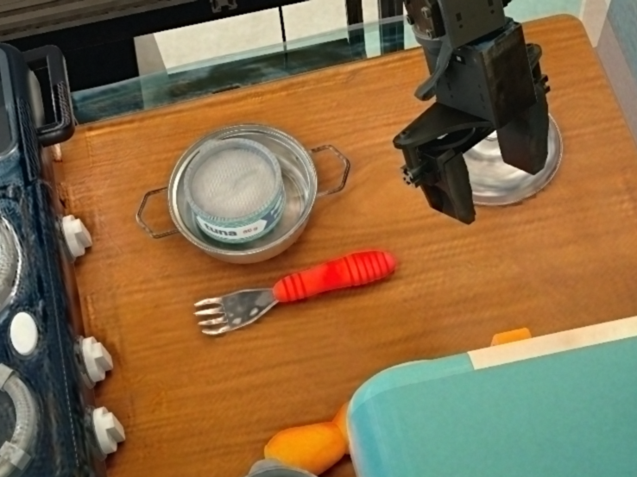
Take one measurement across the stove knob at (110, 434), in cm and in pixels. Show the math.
Real size ≈ 2.9 cm
Edges: (101, 407), (116, 451)
Apparent size = √((116 - 101)² + (451 - 407)²) = 46 px
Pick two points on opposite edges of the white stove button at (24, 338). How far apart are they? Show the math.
Real size ≈ 2.9 cm
Edges: (24, 312), (24, 355)
Apparent size = 355 - 312 = 43 px
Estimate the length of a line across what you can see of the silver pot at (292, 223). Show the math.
Real size ≈ 10.0 cm
Edges: (192, 145), (295, 240)
Apparent size = √((295 - 192)² + (240 - 145)²) = 140 px
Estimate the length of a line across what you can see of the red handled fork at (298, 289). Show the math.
Real size ≈ 11.8 cm
Edges: (222, 313), (396, 260)
Apparent size = √((396 - 222)² + (313 - 260)²) = 182 px
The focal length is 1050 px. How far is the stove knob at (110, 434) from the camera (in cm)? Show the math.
Depth = focal length · real size / apparent size = 1050 · 2.9 / 46 = 66.2 cm
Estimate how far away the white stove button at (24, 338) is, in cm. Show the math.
Depth = focal length · real size / apparent size = 1050 · 2.9 / 43 = 70.8 cm
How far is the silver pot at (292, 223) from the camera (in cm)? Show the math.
Depth = focal length · real size / apparent size = 1050 · 10.0 / 140 = 75.0 cm
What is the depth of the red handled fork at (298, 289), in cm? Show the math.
Depth = focal length · real size / apparent size = 1050 · 11.8 / 182 = 68.1 cm
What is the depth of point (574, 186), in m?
0.697
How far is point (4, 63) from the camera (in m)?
0.766
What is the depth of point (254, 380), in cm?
67.0
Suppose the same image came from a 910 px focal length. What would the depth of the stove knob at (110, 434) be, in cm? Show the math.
Depth = focal length · real size / apparent size = 910 · 2.9 / 46 = 57.4 cm
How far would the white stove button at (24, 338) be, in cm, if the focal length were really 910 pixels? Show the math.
Depth = focal length · real size / apparent size = 910 · 2.9 / 43 = 61.4 cm
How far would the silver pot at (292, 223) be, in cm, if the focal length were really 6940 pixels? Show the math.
Depth = focal length · real size / apparent size = 6940 · 10.0 / 140 = 495.7 cm
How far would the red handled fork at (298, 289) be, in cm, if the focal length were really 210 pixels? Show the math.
Depth = focal length · real size / apparent size = 210 · 11.8 / 182 = 13.6 cm
